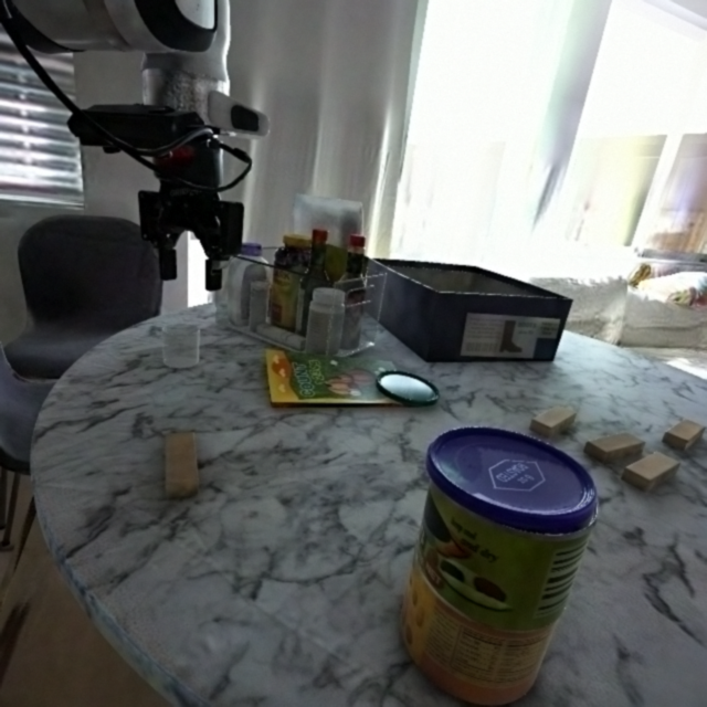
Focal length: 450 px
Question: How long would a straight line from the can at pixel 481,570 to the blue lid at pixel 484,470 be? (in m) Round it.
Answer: 0.05 m.

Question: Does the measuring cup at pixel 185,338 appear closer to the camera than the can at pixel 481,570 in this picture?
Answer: No.

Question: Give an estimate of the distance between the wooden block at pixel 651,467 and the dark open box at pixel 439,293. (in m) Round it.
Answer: 0.35 m.

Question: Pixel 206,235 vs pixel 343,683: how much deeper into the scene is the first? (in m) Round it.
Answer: 0.27 m.

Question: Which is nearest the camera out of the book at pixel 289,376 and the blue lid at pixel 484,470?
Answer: The blue lid.

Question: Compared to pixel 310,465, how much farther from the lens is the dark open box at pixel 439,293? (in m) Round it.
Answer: 0.26 m.

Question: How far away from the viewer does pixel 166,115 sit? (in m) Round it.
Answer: 0.39 m.

